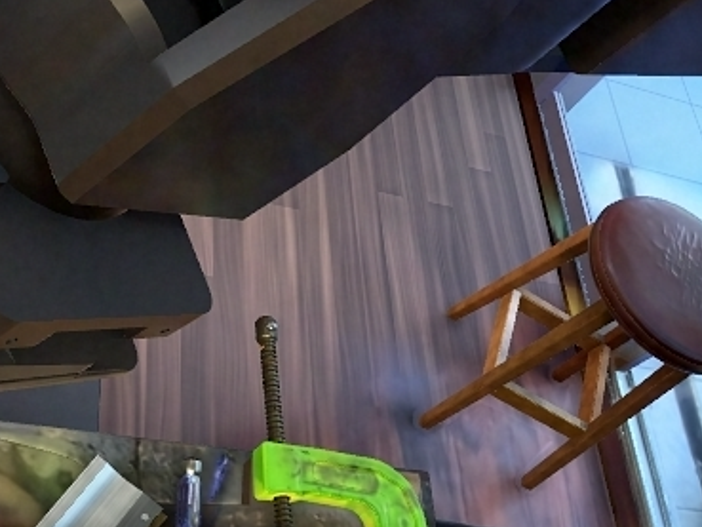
How far does the camera sit from the point at [527, 349] (metres)? Just the number. Answer: 1.56
Where along the depth axis is the brown wooden stool at [695, 311], counting from the camera (metres)? Just the number. Answer: 1.41
What's the distance to the point at [444, 236] from the camera position (metres)? Just the number. Answer: 2.00
As seen in the photo, which lies farther from the camera: the point at [206, 478] or the point at [409, 27]? Answer: point at [206, 478]
The point at [440, 499] and the point at [257, 145]: which one is nearer to the camera? Answer: point at [257, 145]
Give the depth of the point at [390, 419] relative to the camera. Report lengths in metres. Just the number. Answer: 1.68
